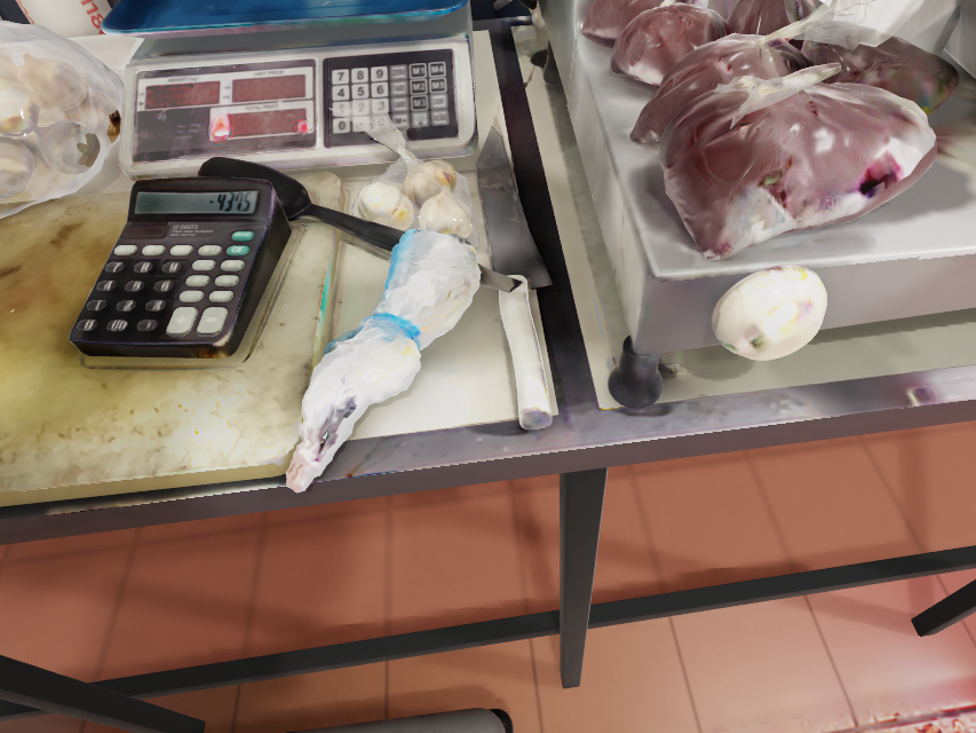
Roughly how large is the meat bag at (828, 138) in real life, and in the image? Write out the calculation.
True span ≈ 13.9 cm
Edge pixels: (664, 186), (923, 111)
Span in pixels = √((923 - 664)² + (186 - 111)²) = 270 px
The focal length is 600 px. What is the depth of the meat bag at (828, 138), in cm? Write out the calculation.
Depth = focal length × true span / span in pixels = 600 × 13.9 / 270 = 30.9 cm
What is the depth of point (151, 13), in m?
0.57
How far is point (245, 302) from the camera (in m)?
0.41
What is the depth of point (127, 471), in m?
0.35
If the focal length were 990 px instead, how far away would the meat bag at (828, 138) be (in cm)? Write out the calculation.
Depth = focal length × true span / span in pixels = 990 × 13.9 / 270 = 51.0 cm
